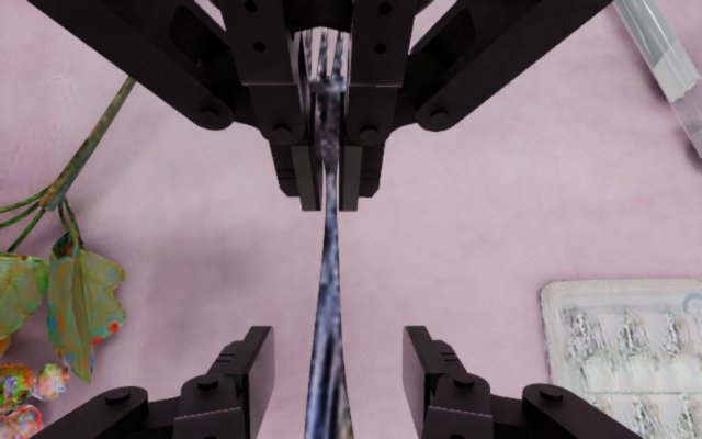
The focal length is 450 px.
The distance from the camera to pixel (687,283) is 10 inches.
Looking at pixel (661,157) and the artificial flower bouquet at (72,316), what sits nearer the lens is the artificial flower bouquet at (72,316).
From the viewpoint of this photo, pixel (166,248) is 11 inches away.
